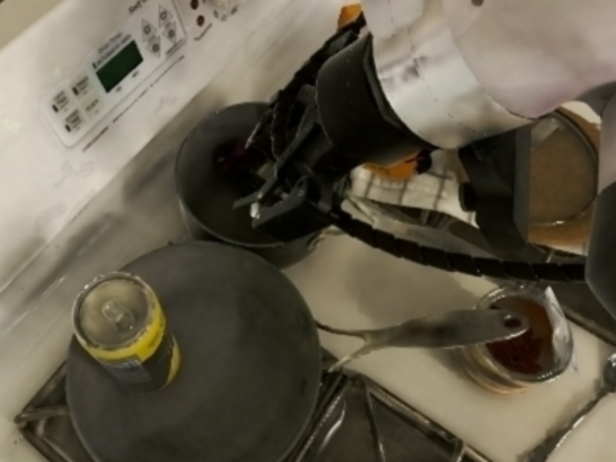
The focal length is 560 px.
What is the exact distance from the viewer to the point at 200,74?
506 millimetres

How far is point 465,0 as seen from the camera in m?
0.234

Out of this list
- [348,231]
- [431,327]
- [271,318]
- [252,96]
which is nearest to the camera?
[348,231]

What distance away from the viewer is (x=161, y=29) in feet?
1.467

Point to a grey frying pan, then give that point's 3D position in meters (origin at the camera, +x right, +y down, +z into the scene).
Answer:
(258, 329), at (-0.047, 0.088, 0.520)

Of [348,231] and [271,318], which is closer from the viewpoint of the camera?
[348,231]

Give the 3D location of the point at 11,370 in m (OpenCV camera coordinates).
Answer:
(-0.277, 0.128, 0.516)

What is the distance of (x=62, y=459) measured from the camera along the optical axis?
495 mm

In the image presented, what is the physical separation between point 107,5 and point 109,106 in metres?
0.079

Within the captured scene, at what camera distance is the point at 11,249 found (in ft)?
1.338

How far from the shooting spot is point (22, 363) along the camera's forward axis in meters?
0.520

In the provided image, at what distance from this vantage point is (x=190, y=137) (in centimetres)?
55.2

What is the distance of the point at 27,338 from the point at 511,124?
47.0 centimetres

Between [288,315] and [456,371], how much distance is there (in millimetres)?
178

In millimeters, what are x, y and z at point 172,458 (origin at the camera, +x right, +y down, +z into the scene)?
(-112, 181, 464)

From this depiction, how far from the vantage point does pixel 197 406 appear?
485 mm

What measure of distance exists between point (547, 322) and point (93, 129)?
1.444 ft
